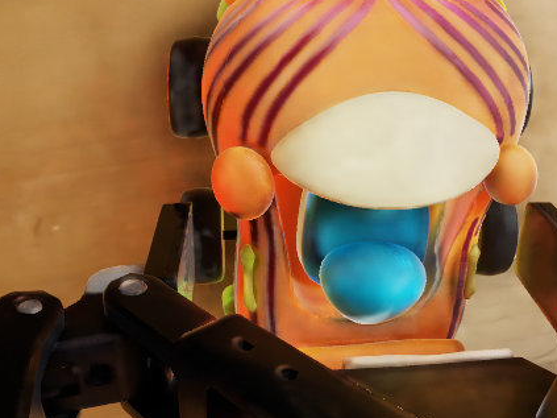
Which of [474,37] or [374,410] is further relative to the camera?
[474,37]

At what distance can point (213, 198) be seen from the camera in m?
0.178

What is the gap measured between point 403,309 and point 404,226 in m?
0.021

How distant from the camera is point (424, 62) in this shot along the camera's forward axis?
0.134m

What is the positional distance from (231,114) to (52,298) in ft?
0.185

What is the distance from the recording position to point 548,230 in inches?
5.79

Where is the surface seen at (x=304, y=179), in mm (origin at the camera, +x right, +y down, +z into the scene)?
(5, -6, 130)

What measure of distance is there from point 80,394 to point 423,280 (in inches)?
3.36

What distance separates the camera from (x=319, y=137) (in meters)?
0.131

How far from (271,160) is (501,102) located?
0.174ft

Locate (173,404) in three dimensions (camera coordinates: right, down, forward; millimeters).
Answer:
(-20, 37, 117)

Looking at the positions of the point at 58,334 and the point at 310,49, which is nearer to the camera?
the point at 58,334

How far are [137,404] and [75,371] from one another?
0.015 m

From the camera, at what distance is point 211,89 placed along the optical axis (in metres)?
0.143

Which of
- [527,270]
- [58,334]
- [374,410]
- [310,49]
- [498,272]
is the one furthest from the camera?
[498,272]

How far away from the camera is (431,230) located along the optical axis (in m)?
0.171

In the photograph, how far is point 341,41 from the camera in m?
0.133

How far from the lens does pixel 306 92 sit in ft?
0.437

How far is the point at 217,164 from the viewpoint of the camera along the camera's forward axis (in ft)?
0.446

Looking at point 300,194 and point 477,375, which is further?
point 300,194

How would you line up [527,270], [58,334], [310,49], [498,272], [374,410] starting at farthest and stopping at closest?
[498,272], [527,270], [310,49], [58,334], [374,410]

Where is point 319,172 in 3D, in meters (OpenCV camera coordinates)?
(0.008, -0.007, 0.129)
